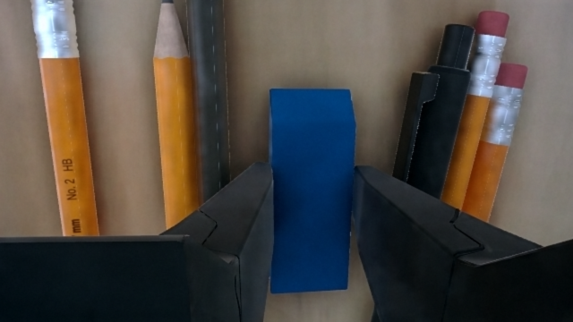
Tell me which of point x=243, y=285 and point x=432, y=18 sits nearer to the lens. point x=243, y=285
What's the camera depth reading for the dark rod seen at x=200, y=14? 96 millimeters
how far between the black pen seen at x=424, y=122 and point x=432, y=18 26 millimeters
